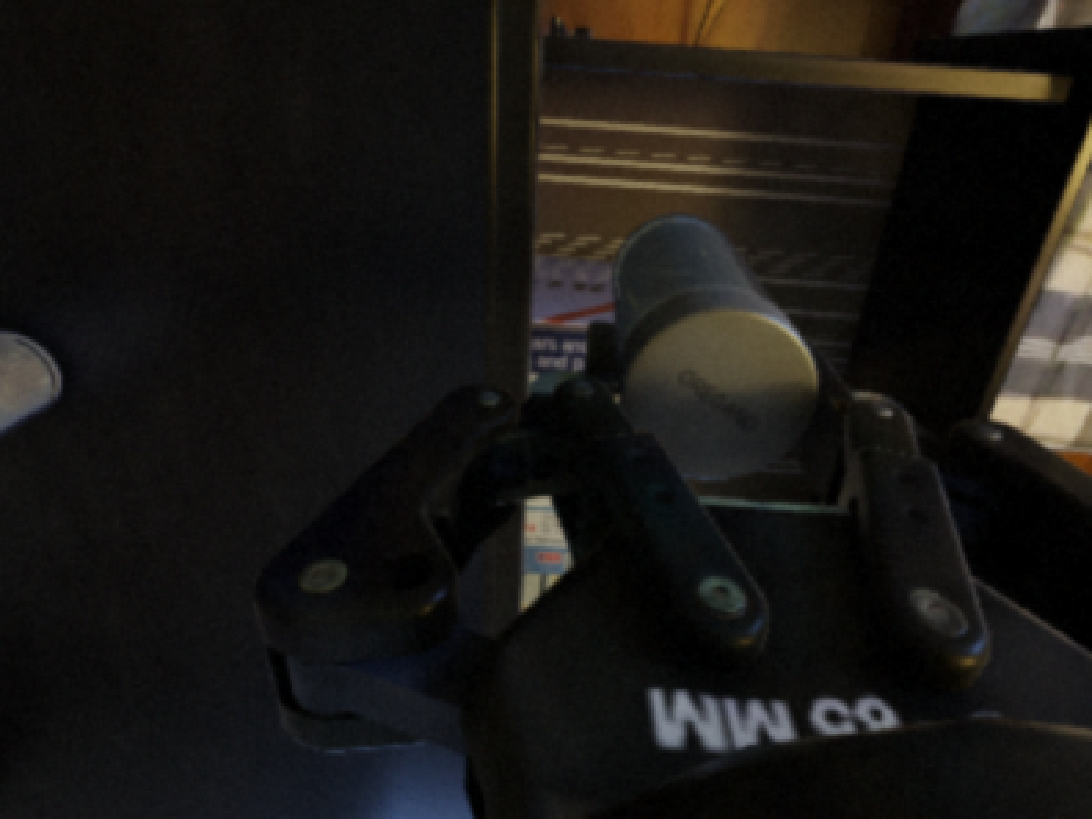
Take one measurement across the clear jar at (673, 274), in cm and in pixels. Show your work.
Real span ≈ 3.9 cm
Endpoints: (612, 296), (738, 253)
Span in pixels = √((738 − 612)² + (296 − 253)²) = 133 px
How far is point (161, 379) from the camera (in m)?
0.301
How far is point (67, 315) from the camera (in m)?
0.288
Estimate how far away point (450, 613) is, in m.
0.079
